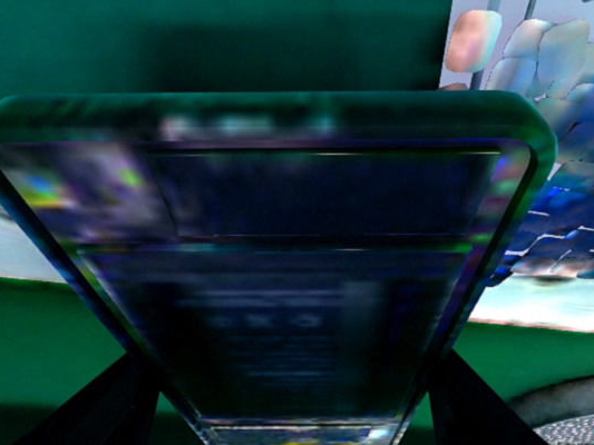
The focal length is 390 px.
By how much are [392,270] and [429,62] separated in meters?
0.049

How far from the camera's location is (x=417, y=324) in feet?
0.249

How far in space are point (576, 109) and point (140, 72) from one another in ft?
0.319

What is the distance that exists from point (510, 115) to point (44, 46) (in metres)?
0.091

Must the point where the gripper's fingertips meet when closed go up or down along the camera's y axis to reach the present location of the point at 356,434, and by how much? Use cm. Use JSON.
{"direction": "down", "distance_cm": 3.9}

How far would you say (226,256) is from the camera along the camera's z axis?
0.201 feet

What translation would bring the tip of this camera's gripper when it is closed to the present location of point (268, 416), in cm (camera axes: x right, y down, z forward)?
(-0.8, 2.4, 1.7)

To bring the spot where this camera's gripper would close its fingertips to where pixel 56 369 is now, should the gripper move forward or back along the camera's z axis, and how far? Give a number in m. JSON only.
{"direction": "forward", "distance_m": 0.094}

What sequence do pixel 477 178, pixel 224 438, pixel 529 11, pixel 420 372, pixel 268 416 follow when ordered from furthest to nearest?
pixel 224 438
pixel 268 416
pixel 420 372
pixel 529 11
pixel 477 178

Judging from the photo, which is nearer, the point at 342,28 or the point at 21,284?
the point at 342,28

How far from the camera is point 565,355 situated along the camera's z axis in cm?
17.1

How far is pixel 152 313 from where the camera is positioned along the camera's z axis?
0.246 ft

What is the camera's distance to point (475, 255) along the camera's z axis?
0.062m

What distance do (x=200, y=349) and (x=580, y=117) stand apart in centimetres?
10.0

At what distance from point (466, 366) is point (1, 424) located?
1.011ft

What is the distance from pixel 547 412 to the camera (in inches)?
7.52

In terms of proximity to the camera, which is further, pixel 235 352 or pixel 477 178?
pixel 235 352

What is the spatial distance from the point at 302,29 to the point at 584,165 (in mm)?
76

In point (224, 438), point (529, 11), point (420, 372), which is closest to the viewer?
point (529, 11)

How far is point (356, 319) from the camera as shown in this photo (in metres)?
0.075

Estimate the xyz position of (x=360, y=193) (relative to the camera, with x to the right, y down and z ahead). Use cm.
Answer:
(0.8, -0.4, 5.1)

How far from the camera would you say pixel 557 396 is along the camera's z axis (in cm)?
19.0

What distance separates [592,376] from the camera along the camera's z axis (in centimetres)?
18.7

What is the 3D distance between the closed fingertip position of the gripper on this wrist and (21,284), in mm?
104

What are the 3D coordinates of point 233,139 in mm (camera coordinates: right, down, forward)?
(-7, -9, 45)

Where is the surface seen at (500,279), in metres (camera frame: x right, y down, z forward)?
(0.066, 0.019, 0.124)
